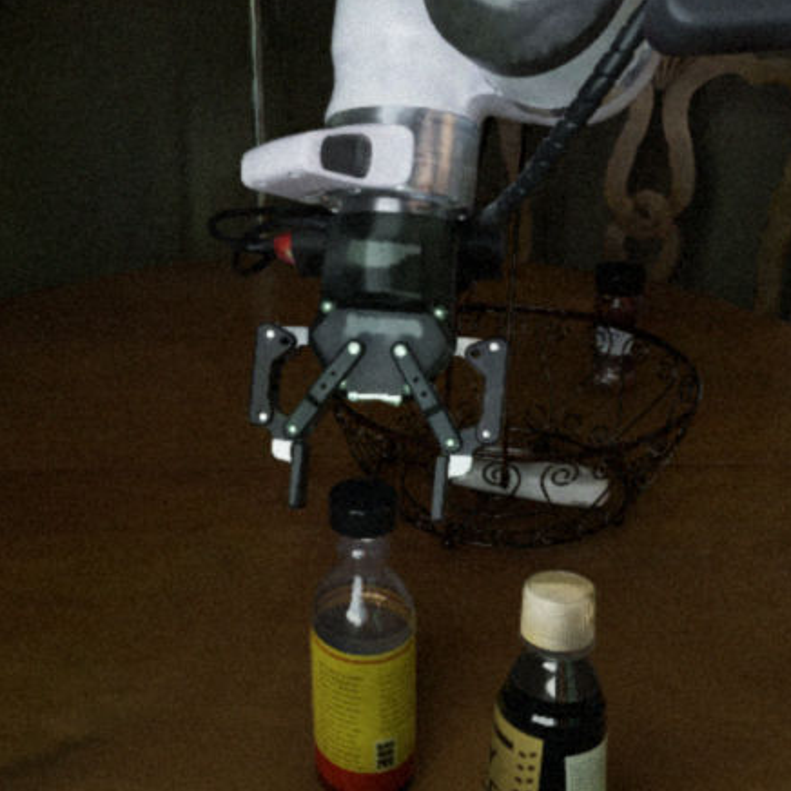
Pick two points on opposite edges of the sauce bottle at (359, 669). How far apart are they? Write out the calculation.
Real size ~ 6.0 cm
Endpoints: (312, 669), (415, 669)
Size in the image = 415 - 312 = 103 px
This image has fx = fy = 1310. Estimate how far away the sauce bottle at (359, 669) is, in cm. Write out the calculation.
Distance = focal length * real size / size in the image = 1310 * 6.0 / 103 = 76.3 cm
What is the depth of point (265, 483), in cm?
116.1
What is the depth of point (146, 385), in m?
1.361
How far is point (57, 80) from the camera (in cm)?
159.9
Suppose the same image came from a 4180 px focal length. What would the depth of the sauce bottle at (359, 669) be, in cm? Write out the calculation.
Distance = focal length * real size / size in the image = 4180 * 6.0 / 103 = 243.5 cm
